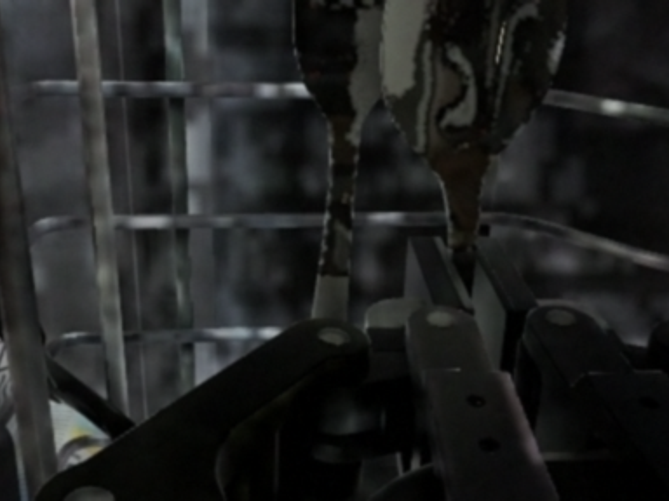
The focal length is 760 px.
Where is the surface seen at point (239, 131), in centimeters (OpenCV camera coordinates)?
(-2.6, -3.2, 20.4)

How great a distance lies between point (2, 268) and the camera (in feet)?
0.316

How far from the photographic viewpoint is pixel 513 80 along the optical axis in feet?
0.493

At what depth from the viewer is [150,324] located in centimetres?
20.5

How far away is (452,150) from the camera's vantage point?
152mm

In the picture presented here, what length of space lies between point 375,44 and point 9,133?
0.290 feet

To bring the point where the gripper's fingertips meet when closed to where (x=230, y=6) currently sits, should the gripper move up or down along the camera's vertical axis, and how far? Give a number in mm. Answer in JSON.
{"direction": "up", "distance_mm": 69}

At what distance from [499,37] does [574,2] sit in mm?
68

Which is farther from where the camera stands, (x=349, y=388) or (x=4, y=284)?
(x=349, y=388)

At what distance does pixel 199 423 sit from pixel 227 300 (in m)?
0.128

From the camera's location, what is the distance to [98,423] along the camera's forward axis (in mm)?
135

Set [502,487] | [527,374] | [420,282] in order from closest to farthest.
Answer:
[502,487] < [527,374] < [420,282]

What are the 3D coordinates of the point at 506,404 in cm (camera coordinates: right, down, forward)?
(2.2, 2.0, 9.7)

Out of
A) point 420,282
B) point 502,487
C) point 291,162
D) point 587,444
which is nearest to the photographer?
point 502,487

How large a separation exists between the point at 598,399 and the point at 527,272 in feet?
0.443

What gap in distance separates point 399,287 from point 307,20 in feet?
0.319

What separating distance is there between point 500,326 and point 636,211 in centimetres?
11.2

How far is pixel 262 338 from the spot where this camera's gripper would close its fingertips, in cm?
4.7

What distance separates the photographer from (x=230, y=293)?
0.223 meters

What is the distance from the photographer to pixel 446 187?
0.495ft

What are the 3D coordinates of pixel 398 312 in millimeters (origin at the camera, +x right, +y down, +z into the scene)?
(12, 11, 140)

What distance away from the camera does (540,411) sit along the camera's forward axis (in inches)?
4.77

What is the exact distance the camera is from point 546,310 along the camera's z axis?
13.0 centimetres

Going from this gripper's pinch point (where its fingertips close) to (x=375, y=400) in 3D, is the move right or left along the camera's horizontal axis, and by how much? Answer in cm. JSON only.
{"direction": "left", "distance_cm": 1.8}

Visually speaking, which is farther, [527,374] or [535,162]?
[535,162]

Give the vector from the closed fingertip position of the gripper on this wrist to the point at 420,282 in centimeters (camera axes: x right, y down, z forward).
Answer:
(-0.8, -0.1, -2.2)

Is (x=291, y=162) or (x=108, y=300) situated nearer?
(x=108, y=300)
